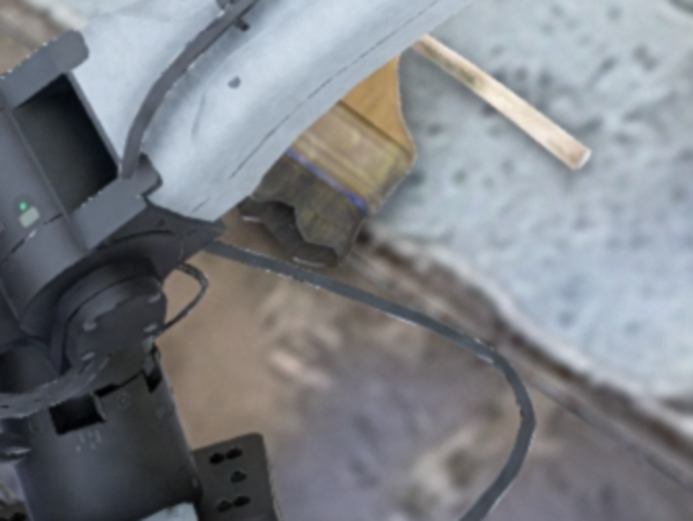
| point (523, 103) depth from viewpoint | 2.25 m |
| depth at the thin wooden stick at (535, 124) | 2.24 m |
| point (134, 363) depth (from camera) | 2.05 m |
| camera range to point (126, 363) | 2.05 m |
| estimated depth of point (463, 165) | 2.25 m |
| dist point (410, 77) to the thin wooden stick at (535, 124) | 0.05 m |
